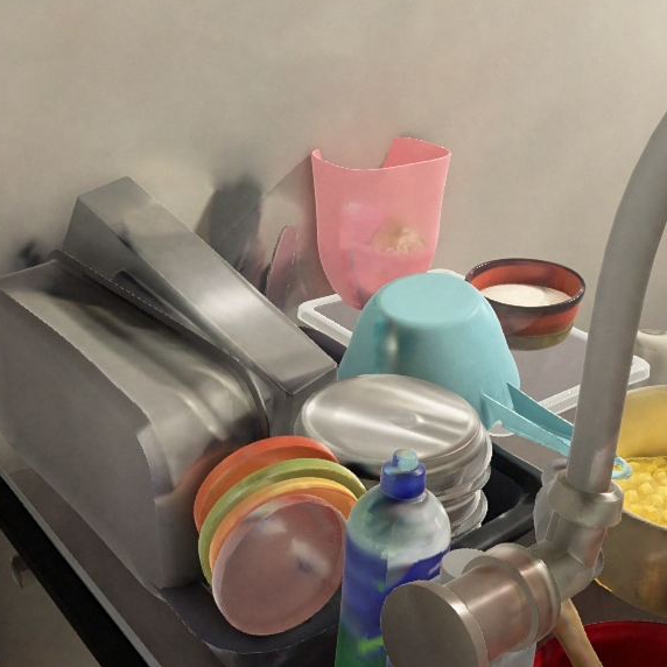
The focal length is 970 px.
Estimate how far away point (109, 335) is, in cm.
66.6
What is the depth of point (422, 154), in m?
1.03
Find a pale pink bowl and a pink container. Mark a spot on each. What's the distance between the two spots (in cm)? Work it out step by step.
Pale pink bowl: at (261, 580), depth: about 59.2 cm
Pink container: at (357, 239), depth: about 95.3 cm
Offset across the image: about 25.8 cm
Depth offset = 95.3 - 59.2 = 36.1 cm
Total distance = sqrt(offset across the image^2 + depth offset^2) = sqrt(25.8^2 + 36.1^2) = 44.4 cm
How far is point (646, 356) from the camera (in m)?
1.15
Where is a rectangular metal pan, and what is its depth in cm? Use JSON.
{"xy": [287, 360], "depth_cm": 73.1}
